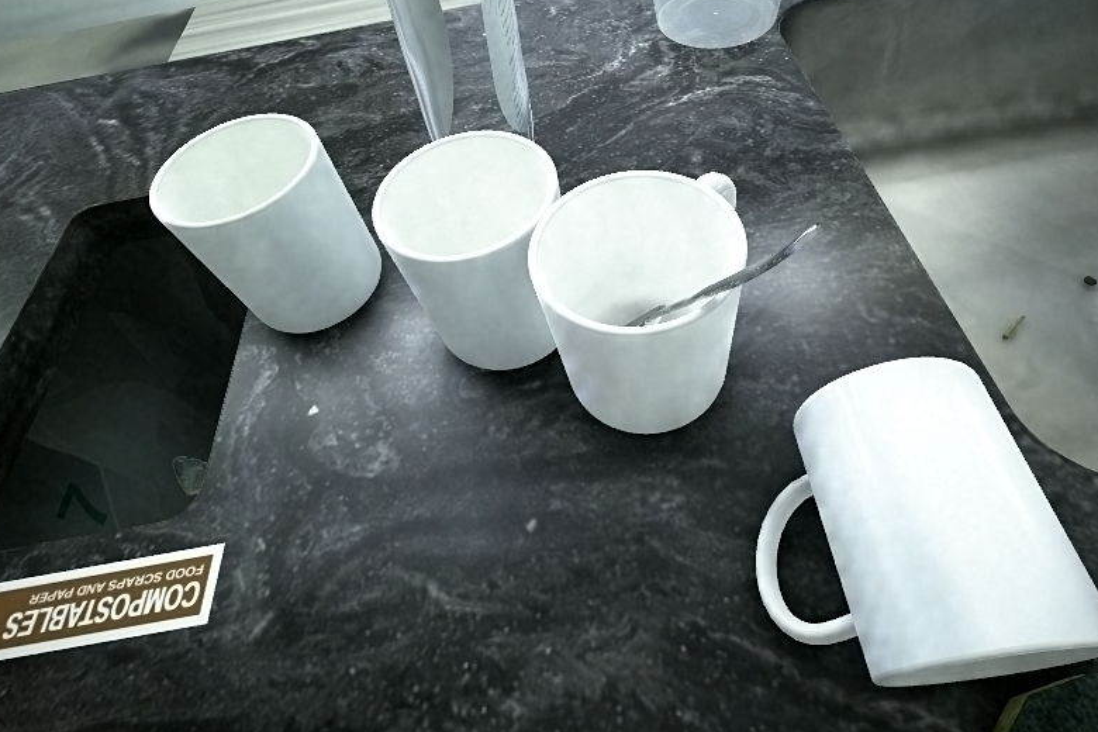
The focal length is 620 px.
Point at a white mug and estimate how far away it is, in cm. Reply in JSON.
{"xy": [938, 513], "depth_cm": 18.0}
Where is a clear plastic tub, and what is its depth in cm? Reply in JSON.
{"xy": [722, 0], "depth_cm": 41.6}
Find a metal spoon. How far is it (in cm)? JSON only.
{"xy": [773, 261], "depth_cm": 15.2}
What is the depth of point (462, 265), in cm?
23.4
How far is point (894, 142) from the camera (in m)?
0.570
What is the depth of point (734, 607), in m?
0.232
